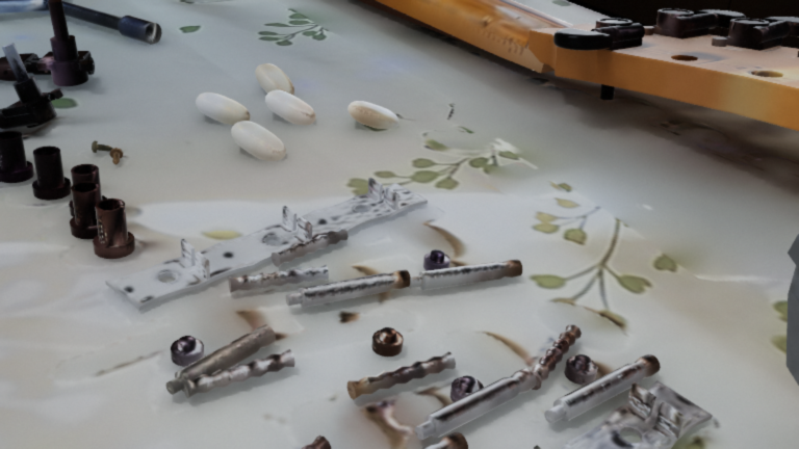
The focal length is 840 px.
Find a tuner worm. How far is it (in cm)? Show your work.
Location: (225, 376)
Endpoints: (183, 389), (294, 357)
Size in pixels = √((294 - 183)² + (389 - 357)²) = 116 px
True size ≈ 2.6 cm
Depth = focal length × true size / size in pixels = 840 × 2.6 / 116 = 18.8 cm
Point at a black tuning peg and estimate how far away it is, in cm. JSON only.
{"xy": [32, 114], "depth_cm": 29.7}
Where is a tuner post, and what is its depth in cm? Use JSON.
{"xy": [464, 410], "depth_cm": 18.2}
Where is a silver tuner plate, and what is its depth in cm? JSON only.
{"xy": [190, 266], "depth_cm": 23.0}
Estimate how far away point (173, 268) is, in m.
0.228
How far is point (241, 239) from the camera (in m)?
0.244
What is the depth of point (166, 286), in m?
0.221
